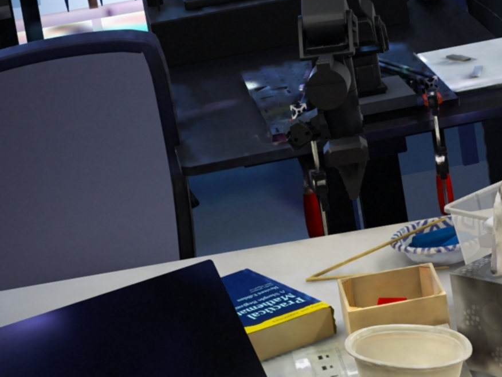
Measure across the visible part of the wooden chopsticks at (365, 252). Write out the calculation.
Physical size ≈ 21.7 cm
Edge pixels: (310, 277), (446, 217)
Size in pixels = √((446 - 310)² + (277 - 217)²) = 149 px
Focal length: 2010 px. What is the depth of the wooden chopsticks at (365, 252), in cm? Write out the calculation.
Depth = focal length · physical size / size in pixels = 2010 · 21.7 / 149 = 292.7 cm
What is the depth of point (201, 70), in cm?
367.5
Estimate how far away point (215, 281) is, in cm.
248.7
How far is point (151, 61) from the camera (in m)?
3.181
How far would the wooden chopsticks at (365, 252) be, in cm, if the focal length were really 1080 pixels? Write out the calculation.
Depth = focal length · physical size / size in pixels = 1080 · 21.7 / 149 = 157.3 cm
